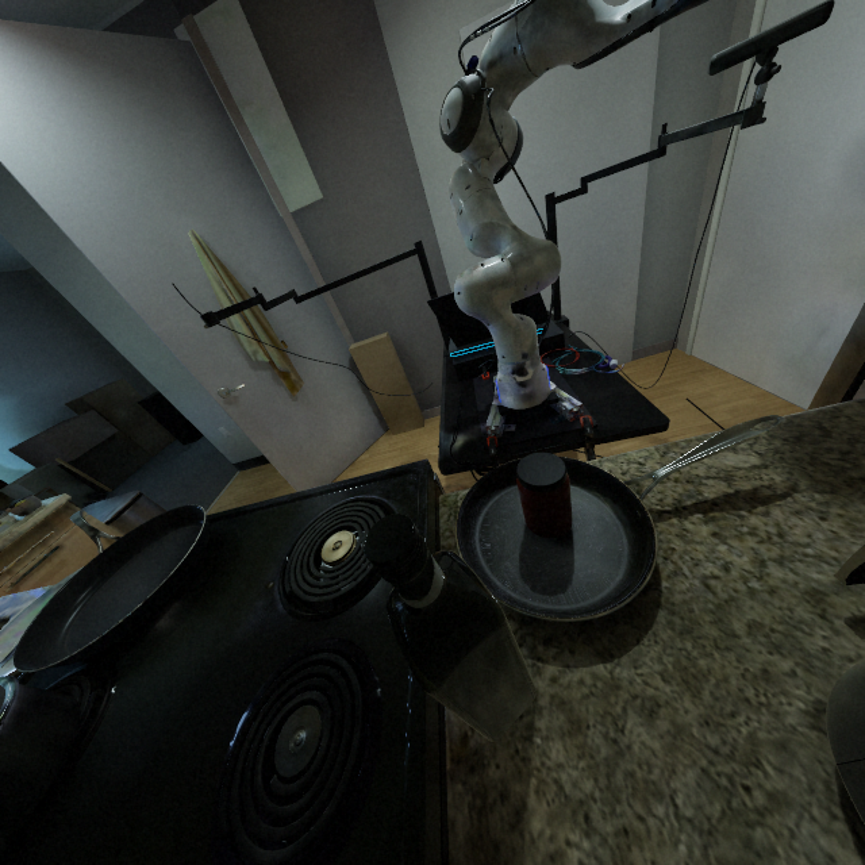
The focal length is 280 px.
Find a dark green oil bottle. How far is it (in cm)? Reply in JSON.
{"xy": [492, 668], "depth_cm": 21.1}
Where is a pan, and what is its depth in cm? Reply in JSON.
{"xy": [608, 521], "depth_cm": 42.9}
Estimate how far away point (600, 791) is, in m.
0.250
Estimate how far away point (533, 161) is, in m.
1.602
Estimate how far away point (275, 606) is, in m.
0.446
